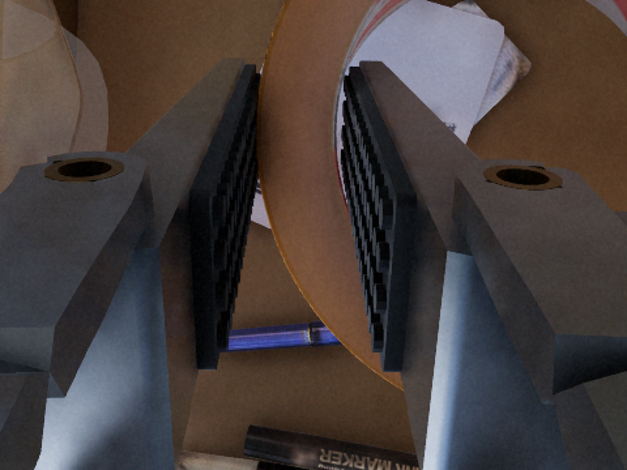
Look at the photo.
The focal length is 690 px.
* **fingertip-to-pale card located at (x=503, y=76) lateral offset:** 96 mm right
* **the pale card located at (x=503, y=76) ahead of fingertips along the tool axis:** 199 mm
